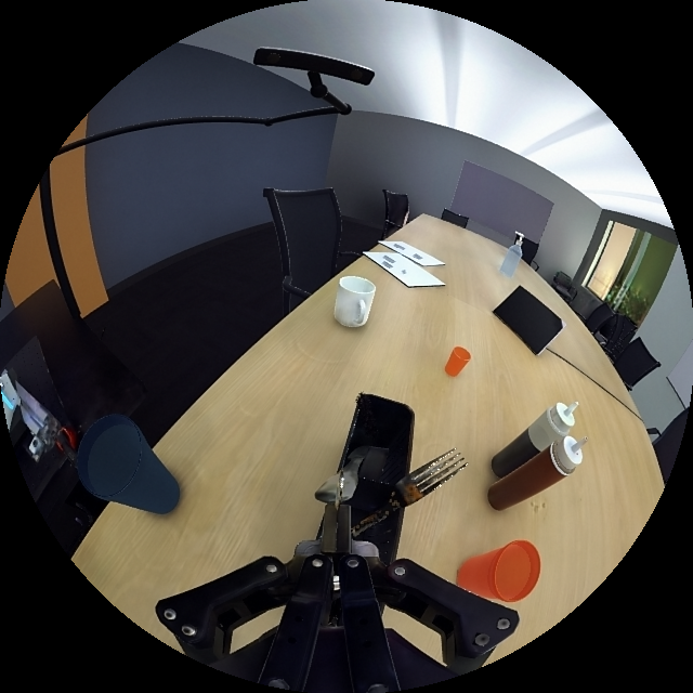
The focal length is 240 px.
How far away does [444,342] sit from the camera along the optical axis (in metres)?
0.549

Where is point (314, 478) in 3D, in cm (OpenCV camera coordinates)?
(-4.0, 16.6, 27.0)

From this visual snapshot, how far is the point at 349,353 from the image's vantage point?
0.459 m

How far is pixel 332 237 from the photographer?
1.020 meters

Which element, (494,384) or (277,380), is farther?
(494,384)

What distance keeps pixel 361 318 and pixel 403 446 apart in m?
0.291

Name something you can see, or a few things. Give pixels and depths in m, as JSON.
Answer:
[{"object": "tablet", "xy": [533, 330], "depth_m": 0.632}, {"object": "white mug", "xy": [357, 302], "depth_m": 0.476}, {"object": "large orange cup", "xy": [494, 565], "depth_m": 0.133}, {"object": "dark utensil", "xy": [407, 486], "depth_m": 0.165}, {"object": "blue cup", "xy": [109, 455], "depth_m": 0.148}]

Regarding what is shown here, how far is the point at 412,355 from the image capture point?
0.489 m

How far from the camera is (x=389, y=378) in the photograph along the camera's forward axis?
427 millimetres

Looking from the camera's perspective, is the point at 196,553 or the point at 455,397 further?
the point at 455,397

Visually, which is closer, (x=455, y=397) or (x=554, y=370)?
(x=455, y=397)

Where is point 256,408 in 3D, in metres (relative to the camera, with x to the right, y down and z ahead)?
(-0.134, 0.092, 0.330)

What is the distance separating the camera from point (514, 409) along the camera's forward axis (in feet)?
1.356

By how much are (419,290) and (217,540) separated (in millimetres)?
802

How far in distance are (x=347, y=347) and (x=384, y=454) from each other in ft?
0.857

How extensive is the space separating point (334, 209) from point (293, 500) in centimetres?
108.1

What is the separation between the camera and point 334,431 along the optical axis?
32.8 centimetres

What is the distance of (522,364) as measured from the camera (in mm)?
548
